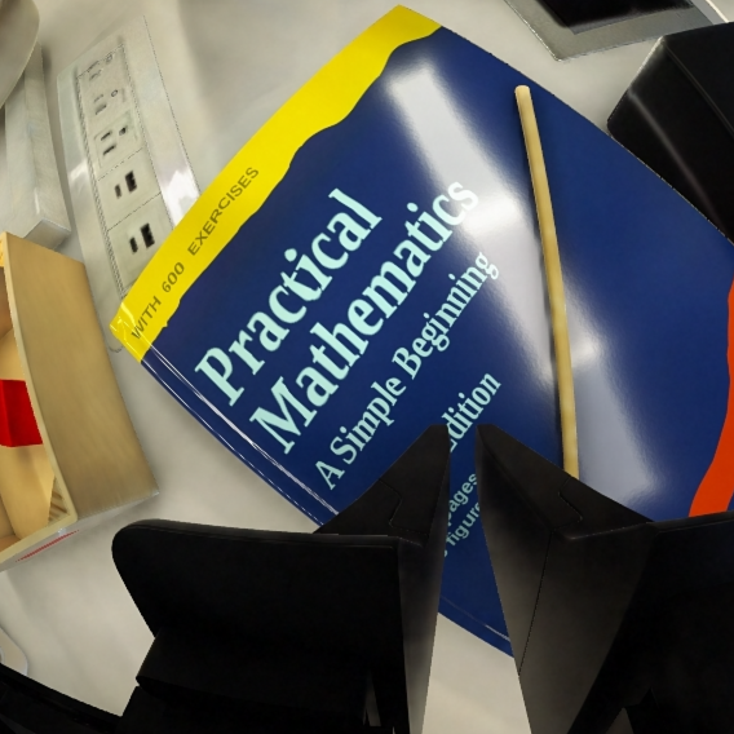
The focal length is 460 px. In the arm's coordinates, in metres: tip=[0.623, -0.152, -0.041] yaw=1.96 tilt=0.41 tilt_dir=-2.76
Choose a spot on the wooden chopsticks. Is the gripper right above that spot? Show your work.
Wooden chopsticks: pixel (545, 226)
Going straight down, the gripper lands at: (451, 431)
Gap right in the picture ≈ 0.032 m
Gap up in the picture ≈ 0.068 m
Picture right, in the arm's axes = (cos(yaw), sin(yaw)) = (cos(1.96), sin(1.96)) = (-0.379, 0.925)
Picture up, in the arm's axes = (-sin(yaw), cos(yaw)) = (-0.925, -0.379)
Move = gap right × picture right + gap up × picture up = 0.032 × (-0.379, 0.925) + 0.068 × (-0.925, -0.379) = (-0.075, 0.004) m
New position = tip + move = (0.623, -0.152) + (-0.075, 0.004) = (0.548, -0.148) m
Distance to move = √((-0.075)² + 0.004²) = 0.075 m
Lined up (within 0.02 m)? 0.075 ≥ 0.02, so no
